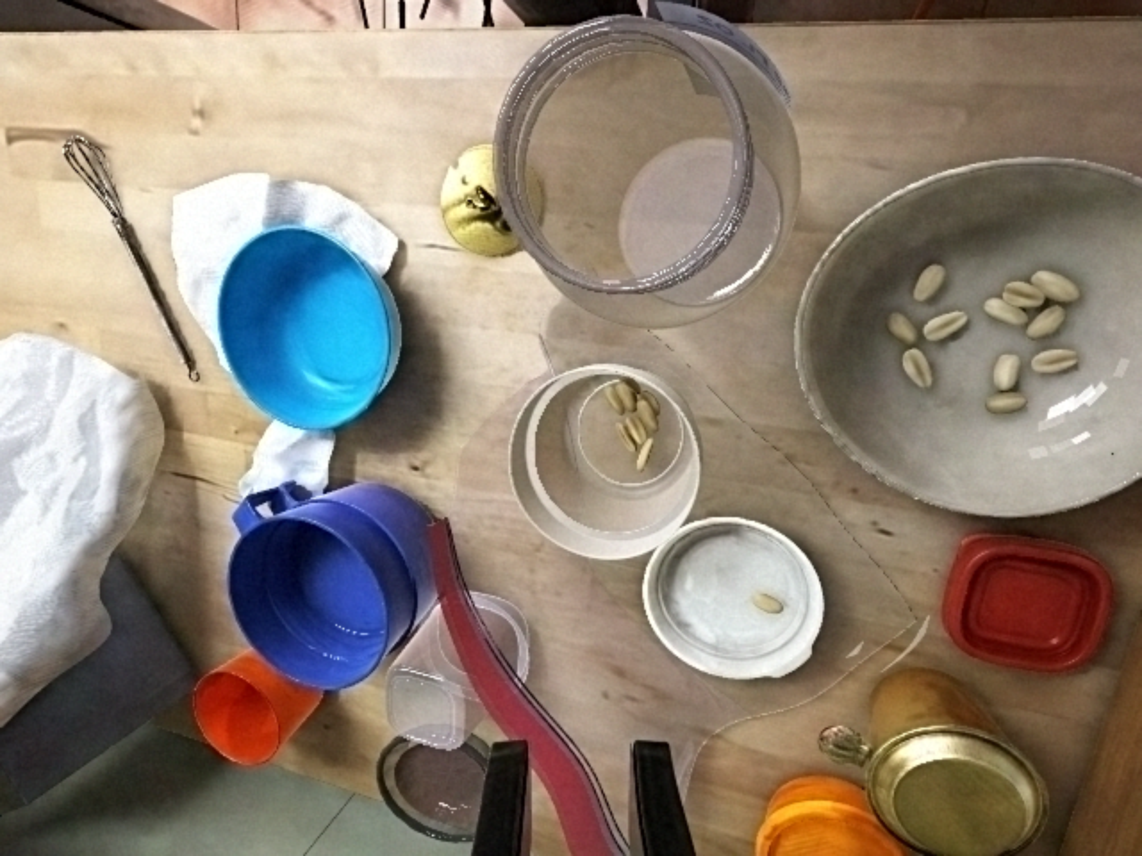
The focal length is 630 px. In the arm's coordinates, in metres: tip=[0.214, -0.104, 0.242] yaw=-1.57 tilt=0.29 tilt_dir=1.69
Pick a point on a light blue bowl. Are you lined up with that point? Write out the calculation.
Light blue bowl: pixel (306, 357)
Spot straight below the gripper: (690, 475)
Offset right in the image: about -0.252 m
Offset up in the image: about 0.044 m
Image right, in the arm's axes = (cos(yaw), sin(yaw)) = (cos(-1.57), sin(-1.57)) = (0.001, -1.000)
Image up, in the arm's axes = (-sin(yaw), cos(yaw)) = (1.000, 0.001)
Move = offset right * image right + offset up * image up = -0.252 * (0.001, -1.000) + 0.044 * (1.000, 0.001) = (0.044, 0.252) m
New position = tip + move = (0.214, -0.104) + (0.044, 0.252) = (0.258, 0.148) m
Distance to move = sqrt(0.044^2 + 0.252^2) = 0.256 m
Lined up (within 0.02 m)? 0.256 >= 0.02, so no
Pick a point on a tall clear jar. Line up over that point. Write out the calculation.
Tall clear jar: pixel (598, 131)
Spot straight below the gripper: (690, 475)
Offset right in the image: about -0.037 m
Offset up in the image: about 0.148 m
Image right, in the arm's axes = (cos(yaw), sin(yaw)) = (cos(-1.57), sin(-1.57)) = (0.001, -1.000)
Image up, in the arm's axes = (-sin(yaw), cos(yaw)) = (1.000, 0.001)
Move = offset right * image right + offset up * image up = -0.037 * (0.001, -1.000) + 0.148 * (1.000, 0.001) = (0.148, 0.037) m
New position = tip + move = (0.214, -0.104) + (0.148, 0.037) = (0.362, -0.067) m
Distance to move = sqrt(0.148^2 + 0.037^2) = 0.153 m
Already lined up (within 0.02 m)? 0.153 >= 0.02, so no
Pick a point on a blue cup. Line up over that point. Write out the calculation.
Blue cup: pixel (409, 518)
Spot straight below the gripper: (690, 475)
Offset right in the image: about -0.172 m
Offset up in the image: about -0.050 m
Image right, in the arm's axes = (cos(yaw), sin(yaw)) = (cos(-1.57), sin(-1.57)) = (0.001, -1.000)
Image up, in the arm's axes = (-sin(yaw), cos(yaw)) = (1.000, 0.001)
Move = offset right * image right + offset up * image up = -0.172 * (0.001, -1.000) + (-0.050) * (1.000, 0.001) = (-0.050, 0.172) m
New position = tip + move = (0.214, -0.104) + (-0.050, 0.172) = (0.164, 0.068) m
Distance to move = sqrt((-0.050)^2 + 0.172^2) = 0.179 m
Already lined up (within 0.02 m)? 0.179 >= 0.02, so no
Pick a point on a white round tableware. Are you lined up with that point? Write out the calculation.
White round tableware: pixel (716, 589)
Spot straight below the gripper: (690, 475)
Offset right in the image: about 0.013 m
Offset up in the image: about -0.081 m
Image right, in the arm's axes = (cos(yaw), sin(yaw)) = (cos(-1.57), sin(-1.57)) = (0.001, -1.000)
Image up, in the arm's axes = (-sin(yaw), cos(yaw)) = (1.000, 0.001)
Move = offset right * image right + offset up * image up = 0.013 * (0.001, -1.000) + (-0.081) * (1.000, 0.001) = (-0.081, -0.013) m
New position = tip + move = (0.214, -0.104) + (-0.081, -0.013) = (0.133, -0.117) m
Distance to move = sqrt((-0.081)^2 + (-0.013)^2) = 0.082 m
Lined up (within 0.02 m)? 0.082 >= 0.02, so no
